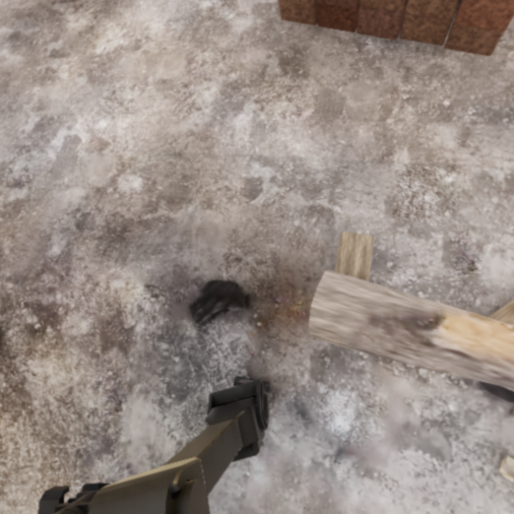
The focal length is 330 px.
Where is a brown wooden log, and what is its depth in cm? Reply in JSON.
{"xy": [392, 323], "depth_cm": 46.8}
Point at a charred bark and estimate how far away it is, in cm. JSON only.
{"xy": [199, 312], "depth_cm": 66.4}
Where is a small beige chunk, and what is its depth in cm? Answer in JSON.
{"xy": [511, 468], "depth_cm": 49.0}
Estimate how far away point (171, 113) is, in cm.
86.7
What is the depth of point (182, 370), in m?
0.648
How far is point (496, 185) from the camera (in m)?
0.659
